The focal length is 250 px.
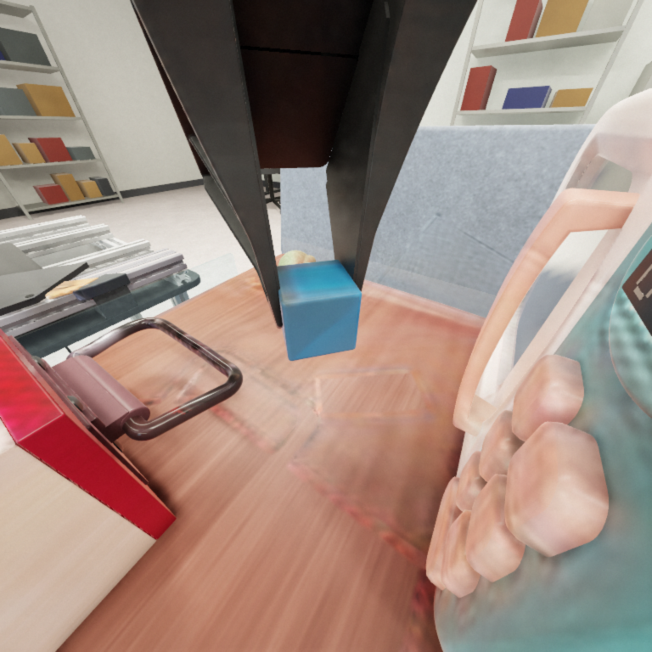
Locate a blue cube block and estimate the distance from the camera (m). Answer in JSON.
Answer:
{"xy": [331, 300], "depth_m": 0.093}

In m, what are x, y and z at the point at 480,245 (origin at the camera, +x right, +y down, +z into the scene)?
(0.179, -0.093, 0.290)

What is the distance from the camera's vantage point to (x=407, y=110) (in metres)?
0.072

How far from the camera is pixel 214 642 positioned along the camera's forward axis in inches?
3.50

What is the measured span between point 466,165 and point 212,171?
0.954ft

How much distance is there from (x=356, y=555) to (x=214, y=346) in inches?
6.63

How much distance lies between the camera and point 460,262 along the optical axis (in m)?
0.306

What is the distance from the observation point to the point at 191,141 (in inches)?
3.69

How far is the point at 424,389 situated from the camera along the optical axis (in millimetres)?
174

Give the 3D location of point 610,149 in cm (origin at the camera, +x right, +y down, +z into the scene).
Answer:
(11.5, -7.1, 10.1)

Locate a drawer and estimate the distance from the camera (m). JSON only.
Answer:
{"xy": [62, 478], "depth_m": 0.070}

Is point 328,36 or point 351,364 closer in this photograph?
point 328,36

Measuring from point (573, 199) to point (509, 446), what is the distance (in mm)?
65

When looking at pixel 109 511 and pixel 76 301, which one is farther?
pixel 76 301

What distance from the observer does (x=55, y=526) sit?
0.073m

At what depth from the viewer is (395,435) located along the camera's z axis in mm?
148

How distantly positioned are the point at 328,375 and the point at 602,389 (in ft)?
0.494

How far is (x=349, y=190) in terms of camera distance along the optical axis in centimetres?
9.7

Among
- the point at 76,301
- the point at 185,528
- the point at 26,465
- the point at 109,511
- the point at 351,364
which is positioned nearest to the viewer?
the point at 26,465
